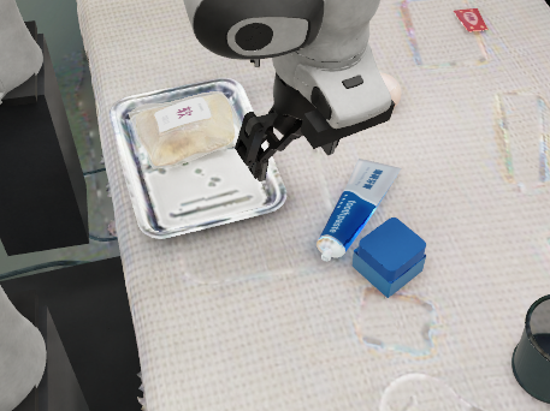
[request] Depth ordering question: pixel (443, 356) in front of the small red packet @ (471, 15) relative to the camera? True or false?
[reply] True.
[request] Estimate the camera's range to the blue box @ (402, 255). [cm] Number only.
[reply] 92.7
[request] What's the range from the camera to pixel (521, 172), in cm? Number only.
[reply] 107.4
[request] Depth of pixel (240, 49) from the viewer, in cm? Number only.
[reply] 68.8
[request] Which would the camera see as farther away: pixel (185, 292) or pixel (15, 138)?
[reply] pixel (15, 138)
[request] Guess how far pixel (34, 380) is from the lens. [cm] Number only.
[reply] 87.5
[request] How far does pixel (179, 256) lie from the point of view of this shot, in cm? Number only.
[reply] 99.4
